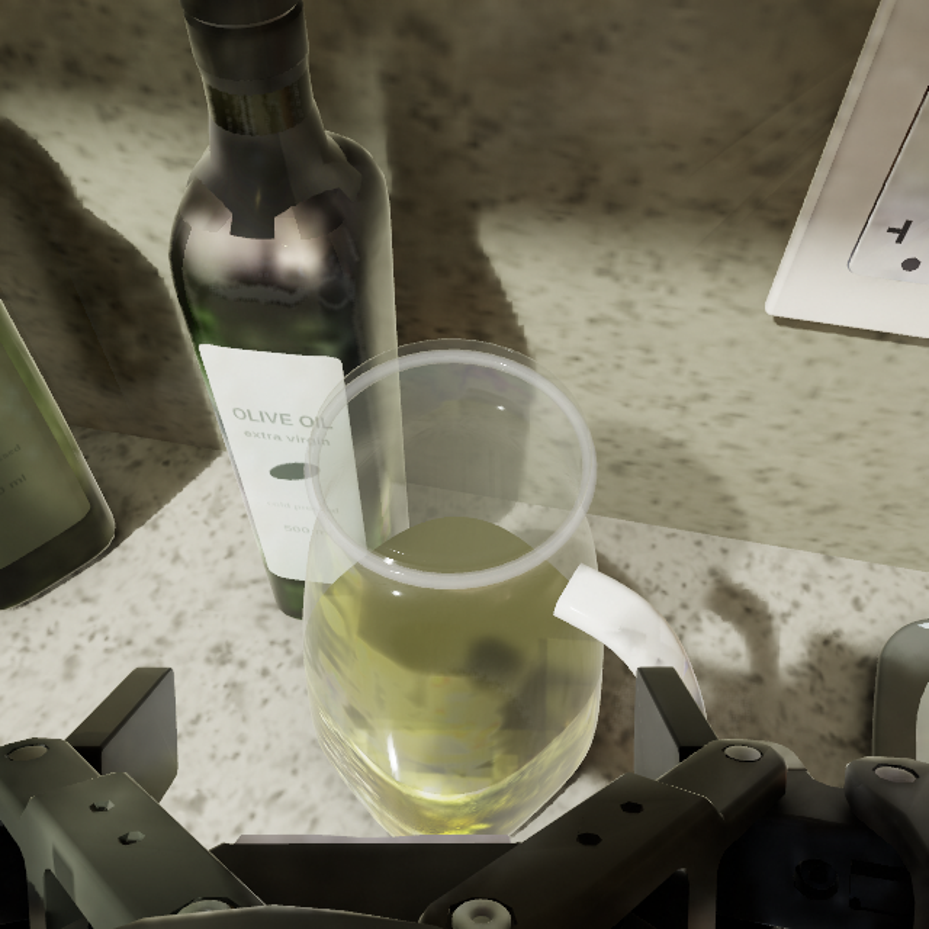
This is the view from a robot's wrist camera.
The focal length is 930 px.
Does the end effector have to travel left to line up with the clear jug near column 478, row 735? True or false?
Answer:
False
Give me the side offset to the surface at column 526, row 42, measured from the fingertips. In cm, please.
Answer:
About 2.8 centimeters to the right.
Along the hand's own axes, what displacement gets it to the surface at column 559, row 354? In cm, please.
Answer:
The gripper should go 4.7 centimeters to the right, 6.6 centimeters up and 17.3 centimeters forward.
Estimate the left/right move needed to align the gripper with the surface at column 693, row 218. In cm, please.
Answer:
Should be 8.3 centimeters to the right.
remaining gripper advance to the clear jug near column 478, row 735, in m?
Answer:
About 0.067 meters.
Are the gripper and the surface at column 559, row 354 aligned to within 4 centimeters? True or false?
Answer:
False
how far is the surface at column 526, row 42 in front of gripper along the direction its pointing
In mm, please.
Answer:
Approximately 89 millimeters.
